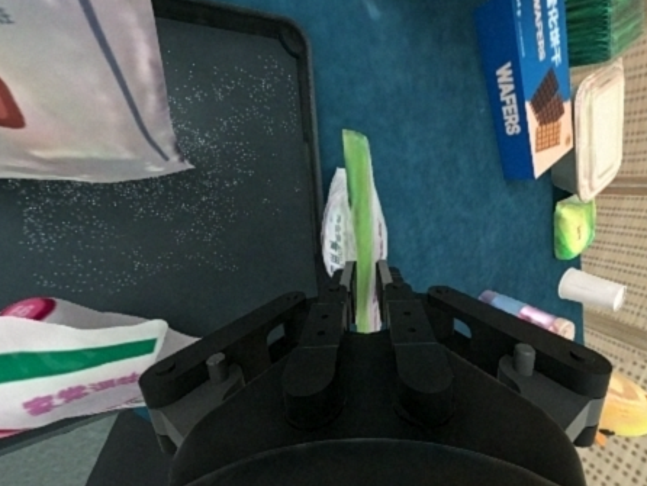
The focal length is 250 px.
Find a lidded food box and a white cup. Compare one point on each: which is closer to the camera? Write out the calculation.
Lidded food box: pixel (563, 170), depth ~ 40.1 cm
White cup: pixel (602, 287), depth ~ 47.8 cm
Compare the depths: 40.1 < 47.8
Closer to the camera: lidded food box
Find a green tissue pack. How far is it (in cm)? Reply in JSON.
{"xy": [575, 222], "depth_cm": 42.8}
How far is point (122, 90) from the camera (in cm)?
10.4
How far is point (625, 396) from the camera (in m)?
0.310
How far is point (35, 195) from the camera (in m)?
0.156
